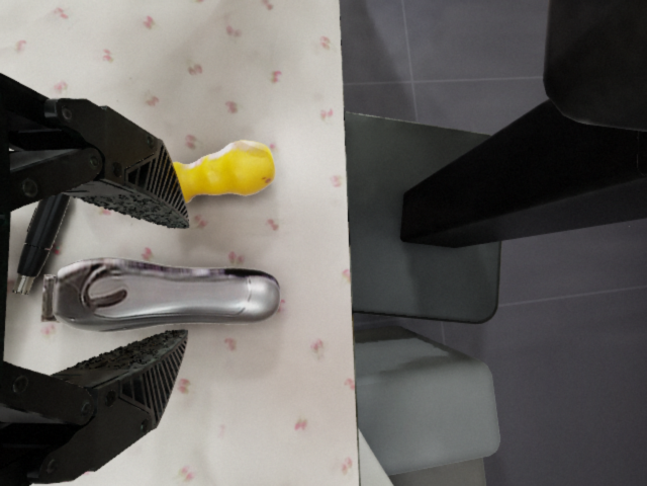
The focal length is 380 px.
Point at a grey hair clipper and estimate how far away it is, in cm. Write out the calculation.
Position in the image: (166, 290)
Edge pixels: (42, 295), (280, 295)
Size in the image = 280 − 42 = 238 px
Real size ≈ 13.4 cm
Distance = focal length × real size ÷ size in the image = 380 × 13.4 ÷ 238 = 21.4 cm
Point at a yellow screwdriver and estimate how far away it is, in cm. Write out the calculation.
Position in the image: (215, 178)
Edge pixels: (219, 151), (233, 194)
Size in the image = √((233 − 219)² + (194 − 151)²) = 45 px
Real size ≈ 2.7 cm
Distance = focal length × real size ÷ size in the image = 380 × 2.7 ÷ 45 = 22.8 cm
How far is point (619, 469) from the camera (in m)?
1.497
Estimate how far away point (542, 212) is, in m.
0.564
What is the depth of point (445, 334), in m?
1.435
